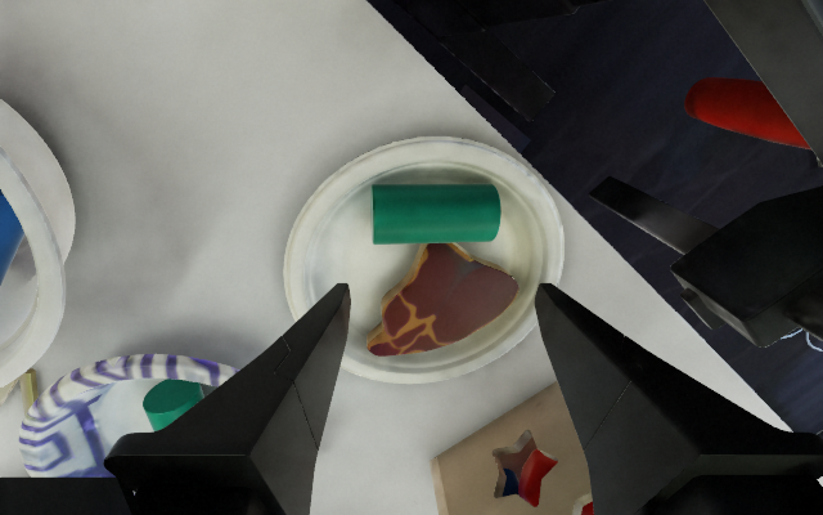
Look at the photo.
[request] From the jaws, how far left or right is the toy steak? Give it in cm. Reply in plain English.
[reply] My estimate is 1.7 centimeters right.
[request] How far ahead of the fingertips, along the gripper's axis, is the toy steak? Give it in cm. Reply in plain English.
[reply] 5.3 centimeters in the pointing direction.
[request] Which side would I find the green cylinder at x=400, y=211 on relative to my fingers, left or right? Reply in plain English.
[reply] I'm going with left.
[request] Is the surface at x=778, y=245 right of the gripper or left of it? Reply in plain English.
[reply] For the surface at x=778, y=245, it's right.
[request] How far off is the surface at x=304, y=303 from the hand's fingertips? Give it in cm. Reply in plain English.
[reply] Looks like 9.7 centimeters.
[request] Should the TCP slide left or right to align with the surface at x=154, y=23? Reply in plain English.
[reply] Hmm, left.
